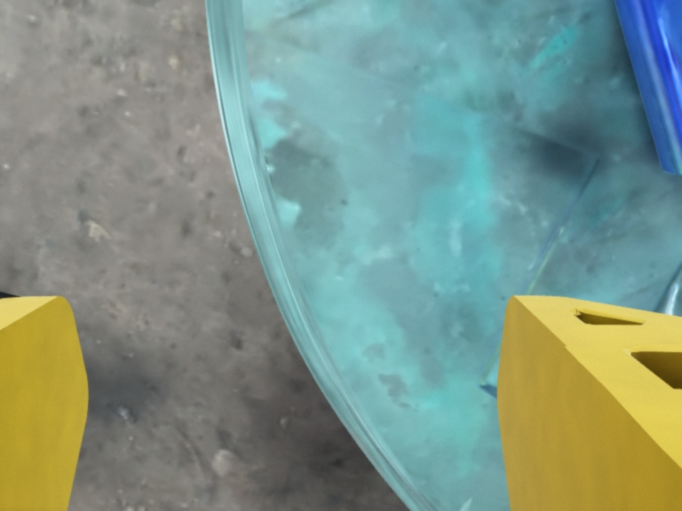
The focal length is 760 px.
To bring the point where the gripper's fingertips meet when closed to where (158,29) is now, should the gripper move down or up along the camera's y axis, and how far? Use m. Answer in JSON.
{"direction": "up", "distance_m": 0.183}

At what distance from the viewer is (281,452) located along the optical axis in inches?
26.68

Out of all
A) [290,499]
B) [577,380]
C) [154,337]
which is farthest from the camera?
[290,499]

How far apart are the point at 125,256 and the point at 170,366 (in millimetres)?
103

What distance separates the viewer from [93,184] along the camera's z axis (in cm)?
61.5

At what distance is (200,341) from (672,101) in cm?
54.8

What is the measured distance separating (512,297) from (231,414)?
61.8 centimetres

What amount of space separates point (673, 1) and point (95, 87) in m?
0.529

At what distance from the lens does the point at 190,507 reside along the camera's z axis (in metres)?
0.686

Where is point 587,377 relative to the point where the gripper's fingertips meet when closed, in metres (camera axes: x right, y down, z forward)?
(0.021, 0.000, -0.029)

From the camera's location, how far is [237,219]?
62.7 centimetres

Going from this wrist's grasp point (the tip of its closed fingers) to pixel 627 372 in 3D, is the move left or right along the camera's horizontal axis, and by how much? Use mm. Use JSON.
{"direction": "right", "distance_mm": 24}

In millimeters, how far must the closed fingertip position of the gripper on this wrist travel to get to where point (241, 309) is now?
573

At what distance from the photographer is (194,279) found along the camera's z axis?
25.10 inches

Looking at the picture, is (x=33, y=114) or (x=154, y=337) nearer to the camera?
(x=33, y=114)

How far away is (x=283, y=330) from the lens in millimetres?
651

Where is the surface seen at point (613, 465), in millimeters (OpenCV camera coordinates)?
(16, 12, 45)

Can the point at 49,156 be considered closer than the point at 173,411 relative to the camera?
Yes

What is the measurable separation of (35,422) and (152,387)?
61.3 centimetres

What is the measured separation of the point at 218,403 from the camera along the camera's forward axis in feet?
2.178

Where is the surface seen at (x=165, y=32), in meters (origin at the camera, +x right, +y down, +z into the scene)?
(-0.136, -0.173, 0.590)

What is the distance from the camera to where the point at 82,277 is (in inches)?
24.90

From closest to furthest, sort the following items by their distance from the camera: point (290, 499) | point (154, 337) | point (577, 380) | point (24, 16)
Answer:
1. point (577, 380)
2. point (24, 16)
3. point (154, 337)
4. point (290, 499)

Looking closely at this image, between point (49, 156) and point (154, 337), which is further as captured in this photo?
point (154, 337)

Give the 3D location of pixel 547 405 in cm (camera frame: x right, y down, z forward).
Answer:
(1.7, 1.2, 6.1)

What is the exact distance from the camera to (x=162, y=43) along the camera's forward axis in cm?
59.2

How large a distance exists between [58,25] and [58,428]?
22.80 inches
